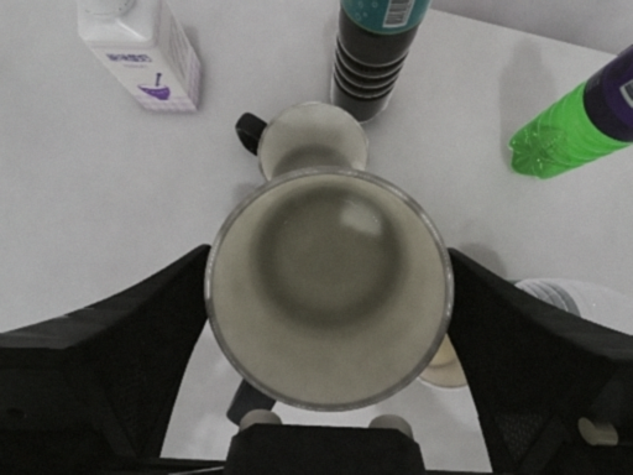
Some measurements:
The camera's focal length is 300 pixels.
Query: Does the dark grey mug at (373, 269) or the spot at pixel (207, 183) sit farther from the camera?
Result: spot at pixel (207, 183)
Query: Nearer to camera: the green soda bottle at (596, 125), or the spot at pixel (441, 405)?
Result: green soda bottle at (596, 125)
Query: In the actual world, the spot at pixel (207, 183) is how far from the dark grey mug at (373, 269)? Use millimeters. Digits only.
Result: 210
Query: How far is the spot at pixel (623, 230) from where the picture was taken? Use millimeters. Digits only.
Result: 304
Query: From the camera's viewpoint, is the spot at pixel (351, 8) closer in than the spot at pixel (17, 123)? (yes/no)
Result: yes
